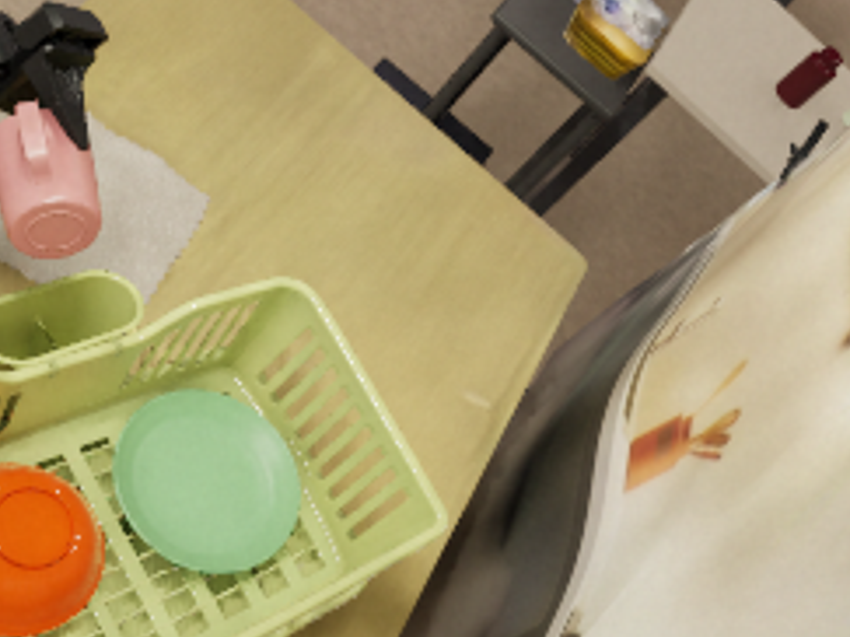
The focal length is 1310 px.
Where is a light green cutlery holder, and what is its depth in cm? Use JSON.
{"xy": [89, 292], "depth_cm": 115.1}
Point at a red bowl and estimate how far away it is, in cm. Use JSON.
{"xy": [8, 568], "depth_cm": 102.2}
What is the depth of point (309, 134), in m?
1.594
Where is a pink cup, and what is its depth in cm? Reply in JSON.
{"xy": [61, 225], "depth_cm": 96.4}
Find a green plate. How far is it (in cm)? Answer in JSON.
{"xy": [211, 509], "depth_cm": 119.3}
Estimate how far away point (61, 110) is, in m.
0.978
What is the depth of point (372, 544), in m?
1.220
